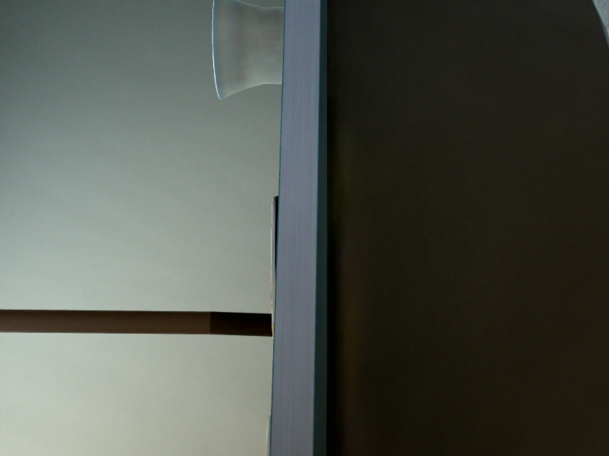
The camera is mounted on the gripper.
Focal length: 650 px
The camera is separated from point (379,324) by 17.4cm.
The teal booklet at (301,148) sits 8.5cm from the camera.
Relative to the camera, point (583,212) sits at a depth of 19.1cm.
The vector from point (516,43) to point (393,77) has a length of 4.0cm.
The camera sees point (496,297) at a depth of 18.2cm.
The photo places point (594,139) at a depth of 19.4cm.
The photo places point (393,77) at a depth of 19.3cm.
